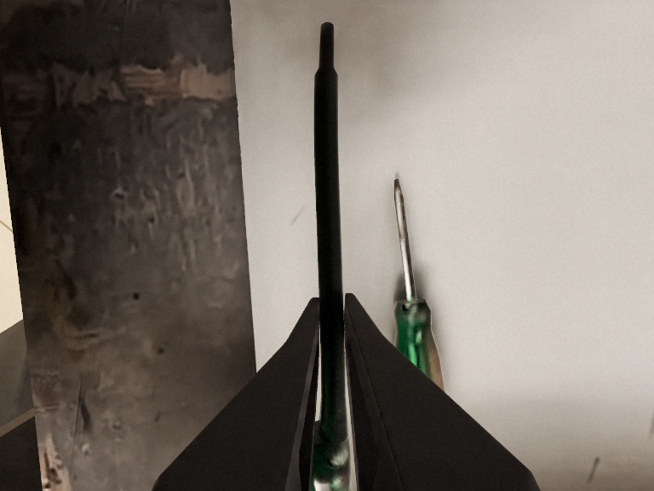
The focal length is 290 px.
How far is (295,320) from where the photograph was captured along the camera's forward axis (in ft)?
0.587

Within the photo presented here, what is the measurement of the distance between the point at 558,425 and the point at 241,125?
0.893ft

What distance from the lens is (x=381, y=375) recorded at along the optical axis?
0.061 meters

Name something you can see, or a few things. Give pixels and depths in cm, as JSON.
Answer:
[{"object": "long green screwdriver", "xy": [332, 343], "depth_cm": 11.1}]

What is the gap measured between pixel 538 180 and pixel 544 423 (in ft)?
0.502

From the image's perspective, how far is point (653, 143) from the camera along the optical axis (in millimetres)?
172

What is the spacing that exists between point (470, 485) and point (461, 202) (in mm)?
161

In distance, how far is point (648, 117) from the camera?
0.561 ft

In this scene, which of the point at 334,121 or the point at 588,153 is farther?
the point at 588,153

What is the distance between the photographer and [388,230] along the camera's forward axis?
176 mm

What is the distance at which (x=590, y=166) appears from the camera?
0.567 ft

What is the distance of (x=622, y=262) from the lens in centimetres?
17.6

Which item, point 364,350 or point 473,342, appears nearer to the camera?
point 364,350

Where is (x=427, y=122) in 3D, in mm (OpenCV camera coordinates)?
(60, -74, 172)

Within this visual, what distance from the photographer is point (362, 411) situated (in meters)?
0.090

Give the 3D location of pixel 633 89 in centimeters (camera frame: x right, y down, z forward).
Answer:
(18.4, -9.3, 17.0)

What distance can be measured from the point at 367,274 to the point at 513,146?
11.7 cm
